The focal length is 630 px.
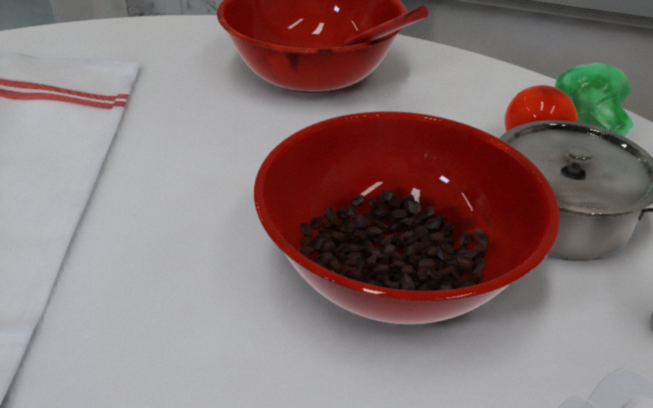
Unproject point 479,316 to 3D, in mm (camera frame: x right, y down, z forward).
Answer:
(83, 62, 344)

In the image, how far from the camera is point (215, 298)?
0.351 metres

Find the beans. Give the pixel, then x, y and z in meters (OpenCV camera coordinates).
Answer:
[412,279], at (0.048, 0.042, 0.349)

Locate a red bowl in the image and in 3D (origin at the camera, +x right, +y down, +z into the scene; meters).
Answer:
[467, 170], at (0.088, -0.021, 0.393)

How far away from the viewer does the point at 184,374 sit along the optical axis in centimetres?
31.1

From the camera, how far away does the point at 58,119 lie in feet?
1.587

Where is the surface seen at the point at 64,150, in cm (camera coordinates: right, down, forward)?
(-19.1, -3.9, 45.8)

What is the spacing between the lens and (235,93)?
53.4cm

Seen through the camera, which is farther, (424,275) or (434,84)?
(434,84)

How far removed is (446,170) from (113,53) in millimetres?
355

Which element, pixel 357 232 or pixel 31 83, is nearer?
pixel 357 232

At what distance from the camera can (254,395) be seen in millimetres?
302

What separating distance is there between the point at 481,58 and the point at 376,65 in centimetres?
13.1

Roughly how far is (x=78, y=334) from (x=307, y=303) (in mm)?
121

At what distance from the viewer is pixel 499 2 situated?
1.224m

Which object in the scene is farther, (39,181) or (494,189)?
(39,181)

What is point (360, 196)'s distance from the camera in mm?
400

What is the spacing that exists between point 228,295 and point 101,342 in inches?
2.75

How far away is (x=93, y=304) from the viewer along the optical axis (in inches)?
13.60

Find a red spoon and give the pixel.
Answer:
(367, 37)
